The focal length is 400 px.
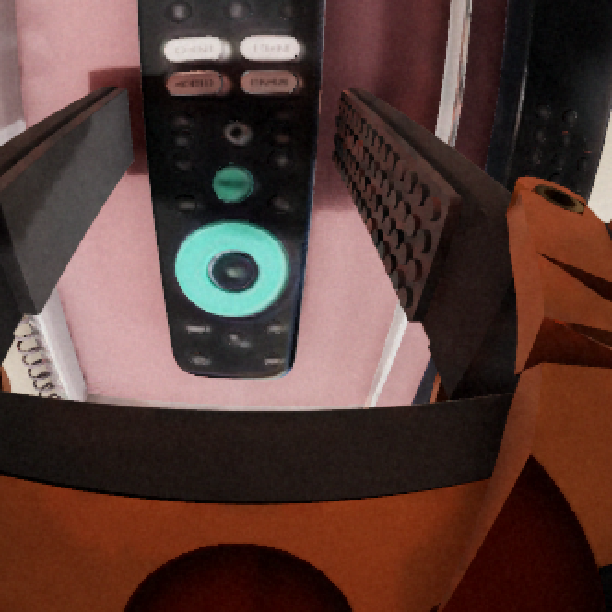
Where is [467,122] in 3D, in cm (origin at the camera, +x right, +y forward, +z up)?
(5.3, 11.3, 5.6)

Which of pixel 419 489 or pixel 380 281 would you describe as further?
pixel 380 281

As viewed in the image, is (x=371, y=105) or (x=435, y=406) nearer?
(x=435, y=406)

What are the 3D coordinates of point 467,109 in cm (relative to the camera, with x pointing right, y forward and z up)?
(5.3, 11.0, 6.0)

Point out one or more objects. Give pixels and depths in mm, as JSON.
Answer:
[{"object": "white lid", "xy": [2, 47], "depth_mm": 73}, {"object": "long black remote", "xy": [542, 129], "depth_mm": 102}]

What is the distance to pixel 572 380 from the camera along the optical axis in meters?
0.017

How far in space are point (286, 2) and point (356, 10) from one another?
0.093 feet

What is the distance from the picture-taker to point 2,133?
0.278 feet

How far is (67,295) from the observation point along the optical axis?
0.135 metres

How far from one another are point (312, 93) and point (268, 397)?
0.130 m

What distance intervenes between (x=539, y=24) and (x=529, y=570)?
0.418 ft

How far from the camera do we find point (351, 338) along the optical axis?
161 millimetres

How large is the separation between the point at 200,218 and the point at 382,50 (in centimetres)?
7.1

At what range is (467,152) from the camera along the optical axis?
0.391ft

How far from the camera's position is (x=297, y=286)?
12.1 centimetres

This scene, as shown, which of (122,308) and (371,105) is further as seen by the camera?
(122,308)

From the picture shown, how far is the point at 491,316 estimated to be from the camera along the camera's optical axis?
0.041 meters

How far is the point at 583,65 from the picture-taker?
0.297ft
